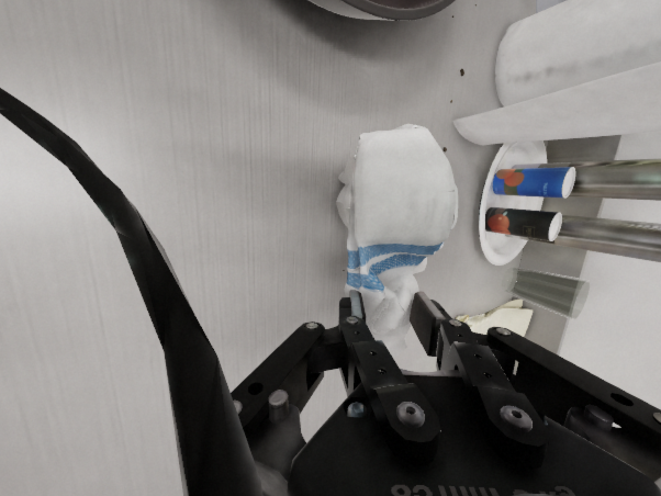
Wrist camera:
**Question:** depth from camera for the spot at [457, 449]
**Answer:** about 6.4 centimetres

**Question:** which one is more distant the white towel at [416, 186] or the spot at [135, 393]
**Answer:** the spot at [135, 393]

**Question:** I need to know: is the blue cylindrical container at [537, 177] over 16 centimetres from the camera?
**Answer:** yes

